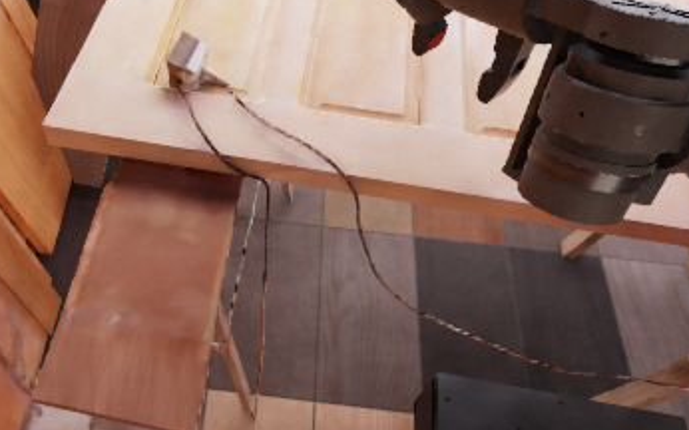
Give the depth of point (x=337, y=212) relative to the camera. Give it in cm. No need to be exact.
208
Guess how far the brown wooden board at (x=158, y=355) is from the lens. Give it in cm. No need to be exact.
74
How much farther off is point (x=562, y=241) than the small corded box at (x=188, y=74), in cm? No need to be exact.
118
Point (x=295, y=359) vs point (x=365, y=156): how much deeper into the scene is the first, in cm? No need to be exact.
76
